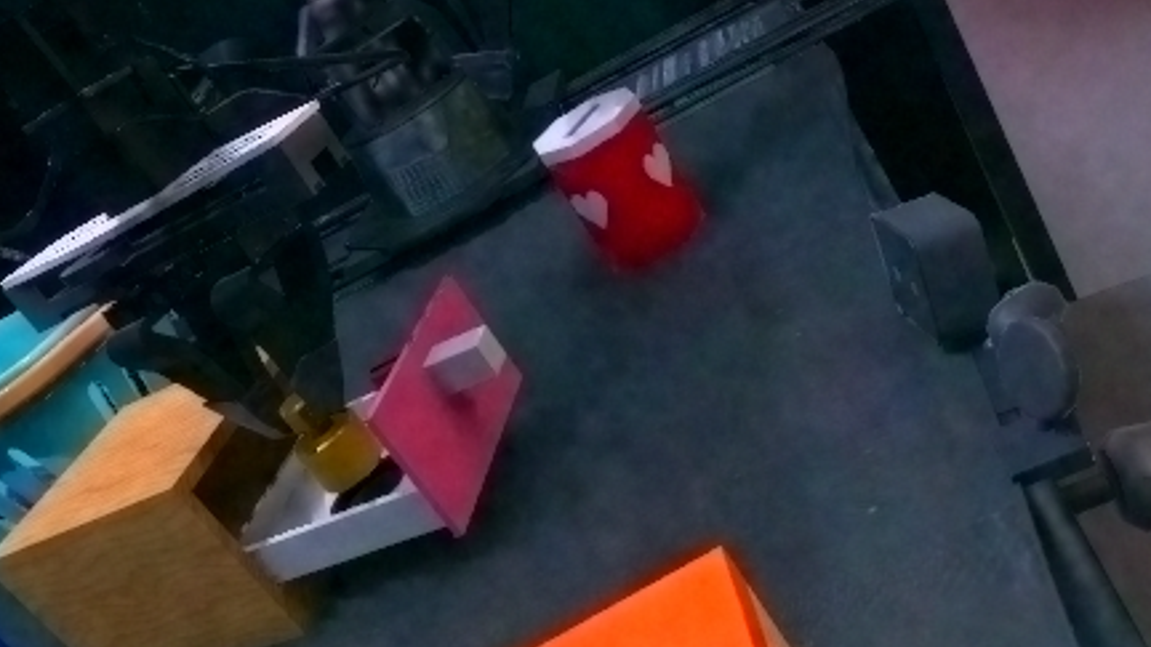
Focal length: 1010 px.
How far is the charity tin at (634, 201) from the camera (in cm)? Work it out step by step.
Real size ≈ 10.2 cm
Edge pixels: (575, 107), (668, 253)
Size in the image = √((668 - 575)² + (253 - 107)²) = 173 px
Distance from the camera = focal length × real size / size in the image = 1010 × 10.2 / 173 = 59.5 cm
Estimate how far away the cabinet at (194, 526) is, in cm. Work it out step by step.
Real size ≈ 24.1 cm
Edge pixels: (16, 598), (513, 400)
Size in the image = √((513 - 16)² + (598 - 400)²) = 535 px
Distance from the camera = focal length × real size / size in the image = 1010 × 24.1 / 535 = 45.5 cm
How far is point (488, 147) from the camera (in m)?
0.818
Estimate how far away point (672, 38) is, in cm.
93.7
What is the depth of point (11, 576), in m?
0.452
